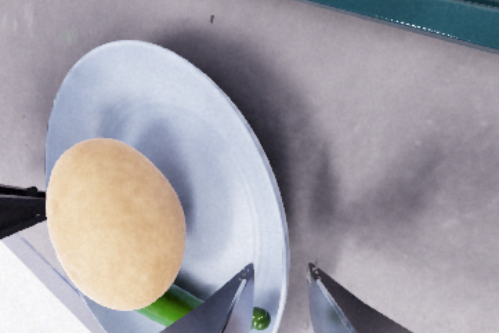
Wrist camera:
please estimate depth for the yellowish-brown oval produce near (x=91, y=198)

Depth: 5.7 in.

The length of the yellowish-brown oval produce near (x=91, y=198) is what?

I'd put the yellowish-brown oval produce near (x=91, y=198) at 3.4 in.

